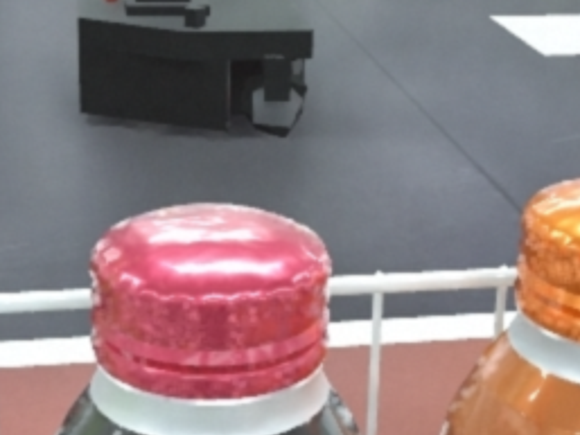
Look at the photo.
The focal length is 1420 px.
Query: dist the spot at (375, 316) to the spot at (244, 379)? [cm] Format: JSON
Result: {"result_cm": 8.2}
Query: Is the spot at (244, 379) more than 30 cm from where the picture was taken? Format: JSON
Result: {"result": false}
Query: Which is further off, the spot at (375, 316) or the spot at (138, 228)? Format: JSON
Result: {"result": "spot at (375, 316)"}
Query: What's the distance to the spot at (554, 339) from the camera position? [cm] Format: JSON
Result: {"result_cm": 24.0}
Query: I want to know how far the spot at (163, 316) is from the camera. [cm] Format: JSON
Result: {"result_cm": 20.9}
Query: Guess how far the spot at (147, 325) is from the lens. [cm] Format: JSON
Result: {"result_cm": 21.1}
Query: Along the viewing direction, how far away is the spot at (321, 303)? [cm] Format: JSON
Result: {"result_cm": 22.1}
